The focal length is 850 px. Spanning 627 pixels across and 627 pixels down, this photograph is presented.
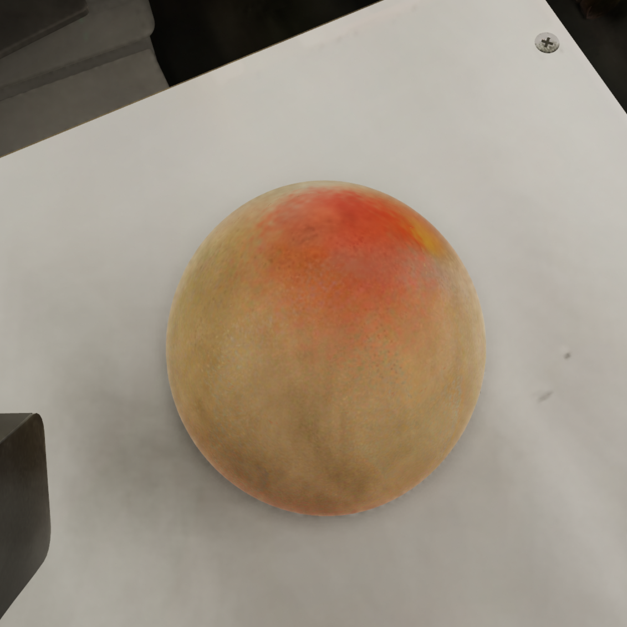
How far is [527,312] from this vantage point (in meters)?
0.238

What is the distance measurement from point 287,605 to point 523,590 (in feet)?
0.195

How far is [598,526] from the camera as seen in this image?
21.8cm

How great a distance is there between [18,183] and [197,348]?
112mm

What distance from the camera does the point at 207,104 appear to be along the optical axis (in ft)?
0.858

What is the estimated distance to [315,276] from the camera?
158mm

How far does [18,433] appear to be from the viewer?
113mm

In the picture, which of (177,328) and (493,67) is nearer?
(177,328)

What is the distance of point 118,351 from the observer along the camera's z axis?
0.773 feet

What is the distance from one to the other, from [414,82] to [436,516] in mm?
132

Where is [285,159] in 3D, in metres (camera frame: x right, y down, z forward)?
(-0.009, -0.046, 0.255)

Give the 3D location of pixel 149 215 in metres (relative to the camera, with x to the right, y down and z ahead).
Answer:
(-0.048, -0.029, 0.249)

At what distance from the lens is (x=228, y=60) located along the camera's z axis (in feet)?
3.970

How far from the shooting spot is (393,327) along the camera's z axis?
0.160m

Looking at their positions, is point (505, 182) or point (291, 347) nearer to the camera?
point (291, 347)

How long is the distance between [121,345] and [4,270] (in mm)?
42

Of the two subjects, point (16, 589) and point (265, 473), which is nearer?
point (16, 589)
